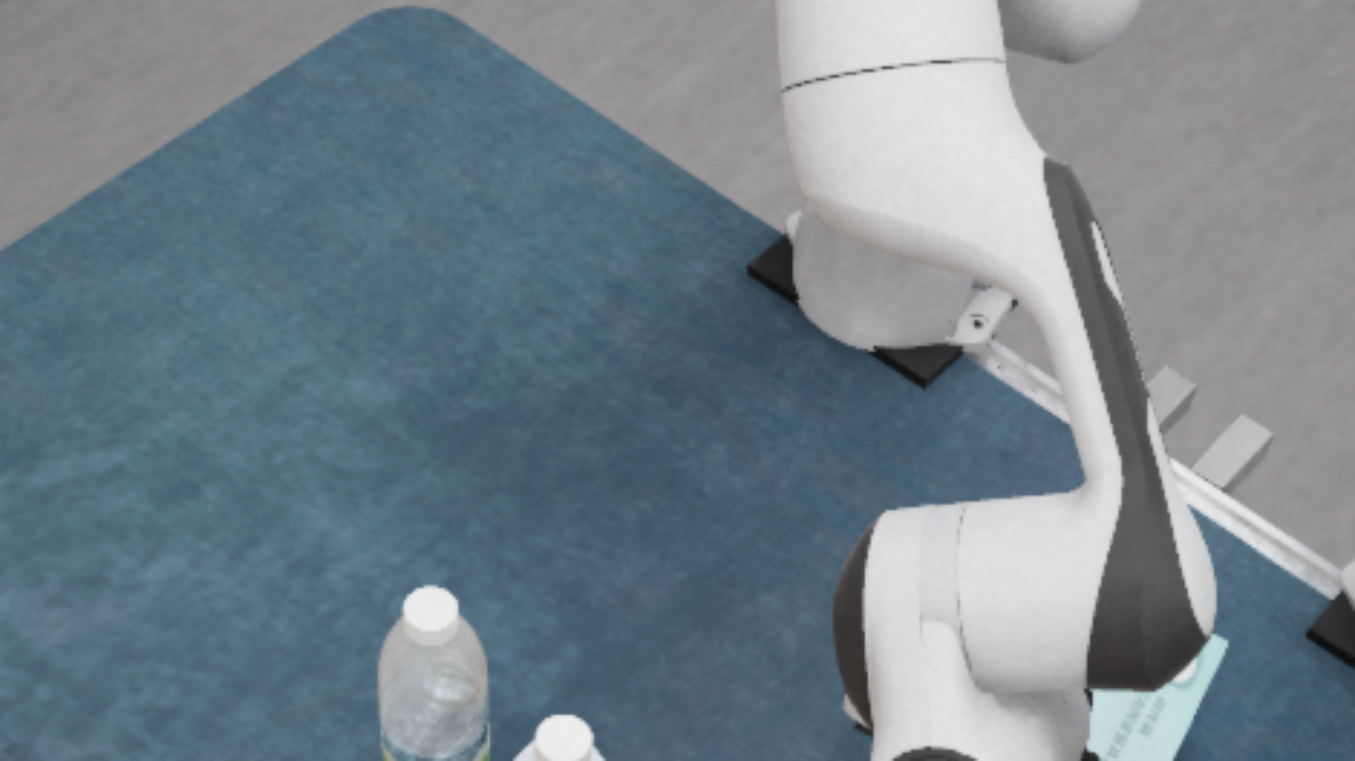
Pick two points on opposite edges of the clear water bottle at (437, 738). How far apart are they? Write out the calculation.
Physical size ≈ 6.4 cm
Edge pixels: (380, 741), (490, 736)
Size in pixels = √((490 - 380)² + (741 - 736)²) = 110 px
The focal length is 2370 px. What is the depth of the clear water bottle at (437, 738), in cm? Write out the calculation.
Depth = focal length · physical size / size in pixels = 2370 · 6.4 / 110 = 137.9 cm
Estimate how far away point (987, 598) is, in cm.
113.1
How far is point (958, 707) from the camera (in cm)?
112.9
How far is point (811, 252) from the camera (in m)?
1.77
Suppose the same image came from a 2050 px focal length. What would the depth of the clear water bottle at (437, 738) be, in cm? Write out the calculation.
Depth = focal length · physical size / size in pixels = 2050 · 6.4 / 110 = 119.3 cm
